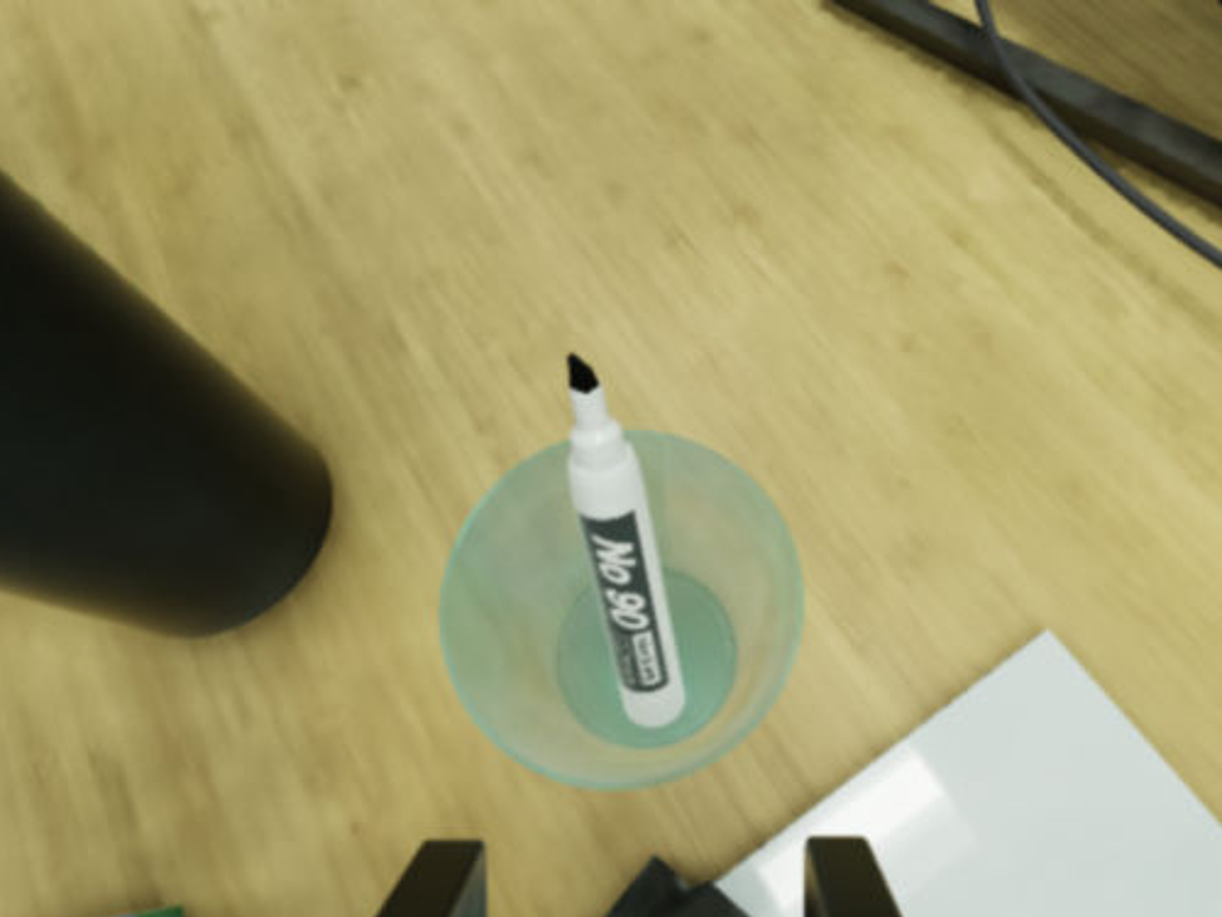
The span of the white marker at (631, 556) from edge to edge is 0.016 m.
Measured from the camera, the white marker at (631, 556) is 0.168 m away.
